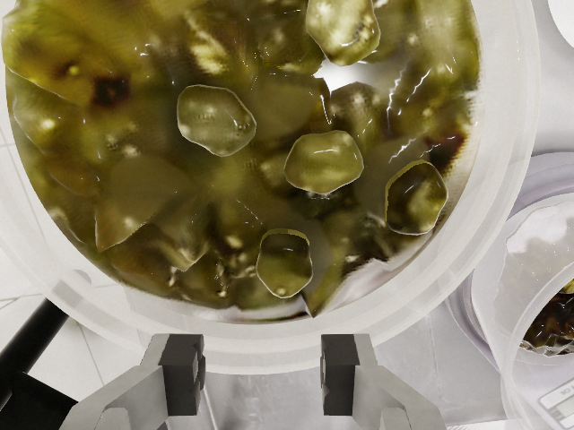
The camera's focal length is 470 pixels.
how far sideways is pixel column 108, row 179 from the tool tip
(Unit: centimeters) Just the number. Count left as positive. 6.3
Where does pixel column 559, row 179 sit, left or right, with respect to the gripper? right
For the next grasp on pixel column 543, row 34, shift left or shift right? right
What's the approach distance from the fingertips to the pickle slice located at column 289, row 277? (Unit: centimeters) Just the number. 4.6
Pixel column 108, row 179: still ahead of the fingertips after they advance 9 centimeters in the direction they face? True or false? false
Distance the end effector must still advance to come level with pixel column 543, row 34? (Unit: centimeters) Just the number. 20.4
